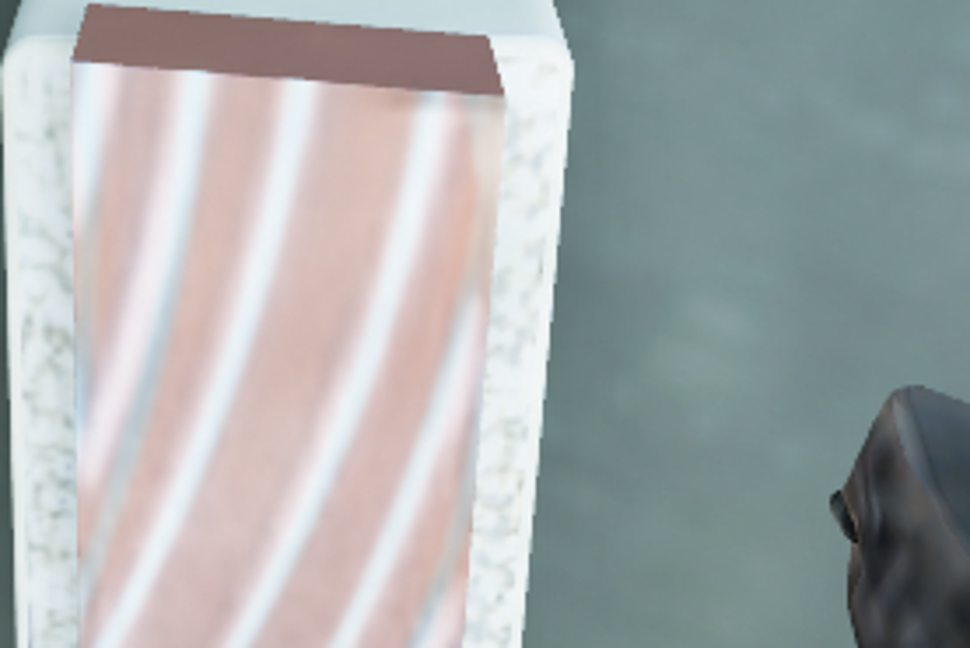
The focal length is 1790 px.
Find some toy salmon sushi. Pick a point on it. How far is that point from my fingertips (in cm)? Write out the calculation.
Where the fingertips would meet: pixel (236, 421), depth ≈ 9.5 cm
Toy salmon sushi: pixel (327, 520), depth ≈ 11.2 cm
Ahead = object depth - fingertip depth = 11.2 - 9.5 = 1.7 cm
Right of the fingertips ≈ 0.5 cm
Down from the fingertips ≈ 0.9 cm
Total distance = sqrt(ahead^2 + right^2 + down^2) = sqrt(1.7^2 + 0.5^2 + 0.9^2) = 2.0 cm
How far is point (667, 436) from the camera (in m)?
0.149
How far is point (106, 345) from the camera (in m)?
0.106
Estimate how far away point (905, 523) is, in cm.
8.5
